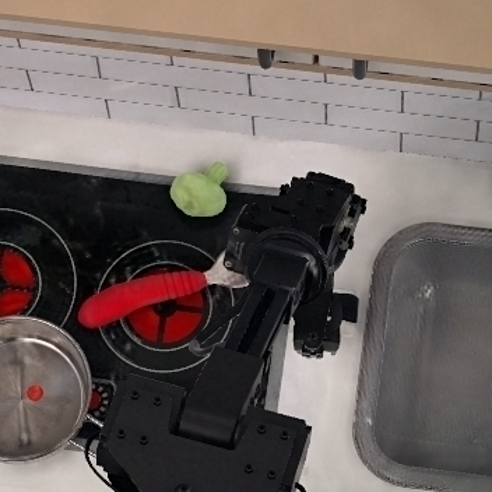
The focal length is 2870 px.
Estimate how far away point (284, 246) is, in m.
1.61
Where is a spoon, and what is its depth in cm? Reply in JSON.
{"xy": [92, 308], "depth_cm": 189.0}
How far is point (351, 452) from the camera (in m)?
1.86
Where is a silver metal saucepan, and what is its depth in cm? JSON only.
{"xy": [0, 399], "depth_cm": 188.6}
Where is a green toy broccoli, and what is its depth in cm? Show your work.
Pixel: (206, 196)
Endpoints: (170, 189), (221, 189)
Size in the image = 221 - 170 = 51 px
True size ≈ 3.4 cm
Distance = focal length · true size / size in the image = 2870 · 3.4 / 51 = 191.3 cm
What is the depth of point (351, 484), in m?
1.86
